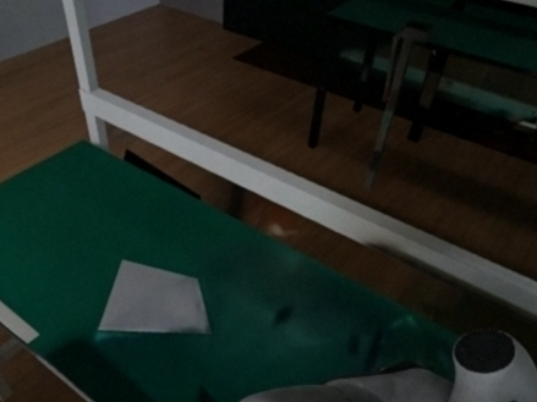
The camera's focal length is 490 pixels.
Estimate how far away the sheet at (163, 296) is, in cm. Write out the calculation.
Actual span ≈ 19.4 cm
Opposite edges: (110, 295), (203, 298)
Span in pixels = √((203 - 110)² + (298 - 295)²) = 93 px
Distance = focal length · actual span / span in pixels = 490 · 19.4 / 93 = 102.2 cm
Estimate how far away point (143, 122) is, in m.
1.26
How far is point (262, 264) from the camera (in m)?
1.10
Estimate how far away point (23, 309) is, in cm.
99.4
